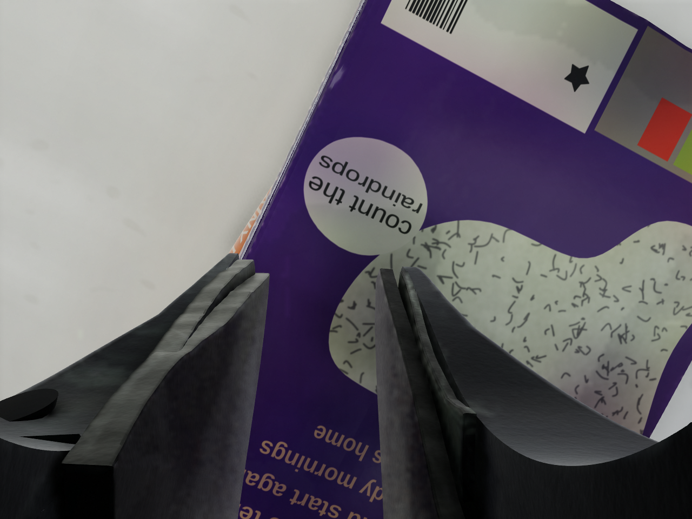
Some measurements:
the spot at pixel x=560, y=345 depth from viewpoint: 223 millimeters
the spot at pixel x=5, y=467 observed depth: 45 millimeters
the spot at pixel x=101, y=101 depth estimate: 242 millimeters
